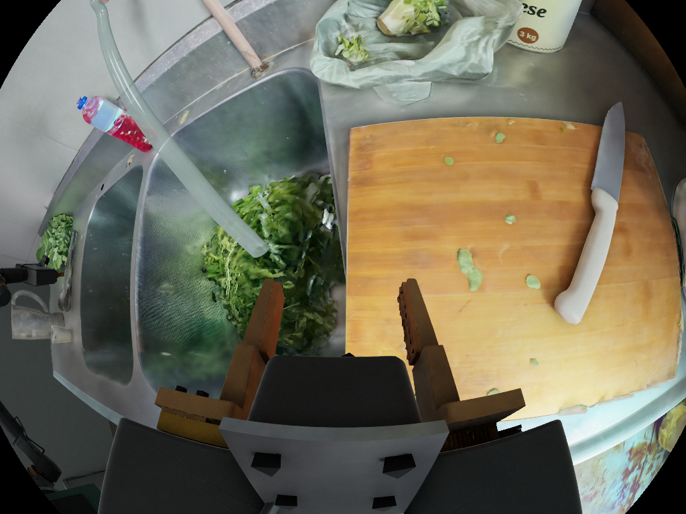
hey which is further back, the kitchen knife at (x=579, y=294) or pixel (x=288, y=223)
pixel (x=288, y=223)
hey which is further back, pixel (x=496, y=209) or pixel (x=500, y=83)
pixel (x=500, y=83)
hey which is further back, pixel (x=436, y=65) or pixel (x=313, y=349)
pixel (x=313, y=349)
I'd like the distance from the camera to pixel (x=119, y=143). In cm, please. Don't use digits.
forty-six centimetres
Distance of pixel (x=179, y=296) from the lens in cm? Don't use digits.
forty-seven centimetres
